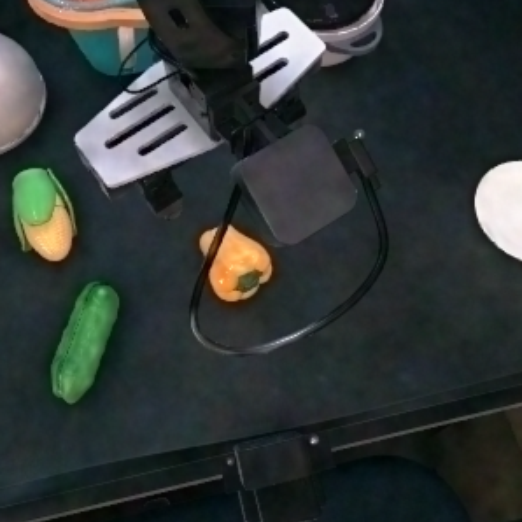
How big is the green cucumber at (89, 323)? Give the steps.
Physical size ≈ 9.1 cm
Edges: (63, 399), (105, 282)
Size in the image = √((105 - 63)² + (399 - 282)²) = 124 px
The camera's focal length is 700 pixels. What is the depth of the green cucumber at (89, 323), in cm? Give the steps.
Distance = focal length · physical size / size in the image = 700 · 9.1 / 124 = 51.4 cm
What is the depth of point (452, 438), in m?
1.12
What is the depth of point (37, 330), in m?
0.56
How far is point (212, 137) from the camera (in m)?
0.37
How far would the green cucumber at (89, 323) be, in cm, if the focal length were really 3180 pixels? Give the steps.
Distance = focal length · physical size / size in the image = 3180 · 9.1 / 124 = 233.4 cm
